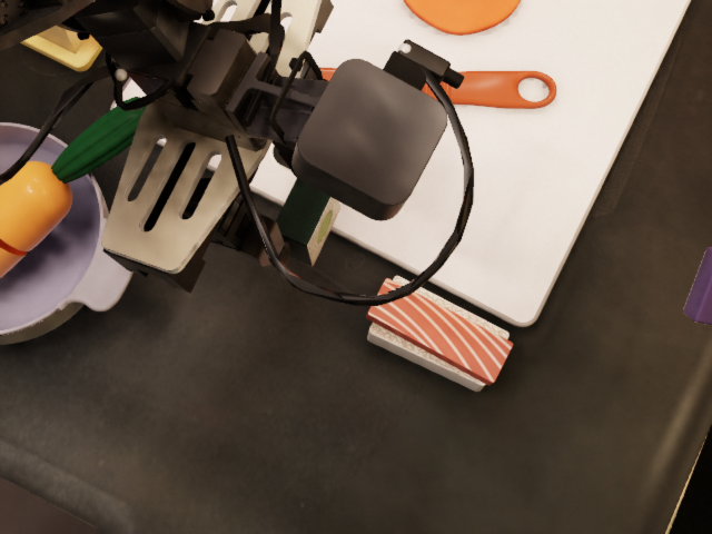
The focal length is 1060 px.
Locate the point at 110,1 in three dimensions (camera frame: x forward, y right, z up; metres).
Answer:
(0.388, -0.089, 0.097)

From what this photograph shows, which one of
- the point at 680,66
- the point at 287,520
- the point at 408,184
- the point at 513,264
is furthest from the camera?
the point at 680,66

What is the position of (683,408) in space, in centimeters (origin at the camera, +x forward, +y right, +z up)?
(59.5, 18.3, -7.9)

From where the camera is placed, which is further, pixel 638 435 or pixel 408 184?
pixel 638 435

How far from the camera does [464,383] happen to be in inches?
23.04

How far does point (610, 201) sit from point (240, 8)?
0.867ft

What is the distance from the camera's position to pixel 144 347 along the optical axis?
59.2cm

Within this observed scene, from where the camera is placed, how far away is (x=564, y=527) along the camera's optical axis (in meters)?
0.57

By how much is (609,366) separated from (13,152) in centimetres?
35.6

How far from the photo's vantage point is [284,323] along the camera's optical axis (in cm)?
59.9

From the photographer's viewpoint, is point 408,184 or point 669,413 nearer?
point 408,184

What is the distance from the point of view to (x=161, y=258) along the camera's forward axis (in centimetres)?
43.5

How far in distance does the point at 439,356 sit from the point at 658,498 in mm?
144

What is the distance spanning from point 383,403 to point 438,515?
2.66 inches

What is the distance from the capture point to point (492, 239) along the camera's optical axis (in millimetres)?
611

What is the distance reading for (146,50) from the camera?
405mm

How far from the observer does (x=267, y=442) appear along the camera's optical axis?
0.58 m
